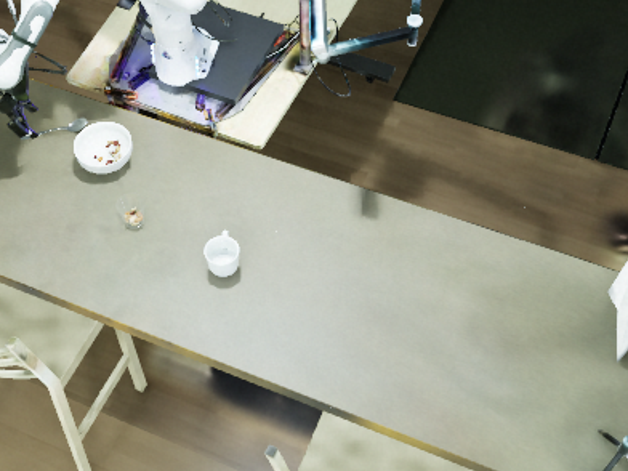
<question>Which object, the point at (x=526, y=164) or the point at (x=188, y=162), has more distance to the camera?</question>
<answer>The point at (x=526, y=164).</answer>
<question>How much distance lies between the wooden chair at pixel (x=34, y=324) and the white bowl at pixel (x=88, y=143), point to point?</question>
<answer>0.55 m.</answer>
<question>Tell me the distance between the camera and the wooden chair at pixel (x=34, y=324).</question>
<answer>2.94 m.</answer>
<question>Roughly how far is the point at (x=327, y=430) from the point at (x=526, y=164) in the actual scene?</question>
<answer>1.70 m.</answer>
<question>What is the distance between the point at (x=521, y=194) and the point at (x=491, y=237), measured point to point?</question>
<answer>1.26 m.</answer>
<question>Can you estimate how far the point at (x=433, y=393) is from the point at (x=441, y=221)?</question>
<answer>0.51 m.</answer>
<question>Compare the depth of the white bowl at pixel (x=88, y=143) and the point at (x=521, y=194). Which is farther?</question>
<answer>The point at (x=521, y=194).</answer>
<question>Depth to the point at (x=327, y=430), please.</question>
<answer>2.75 m.</answer>
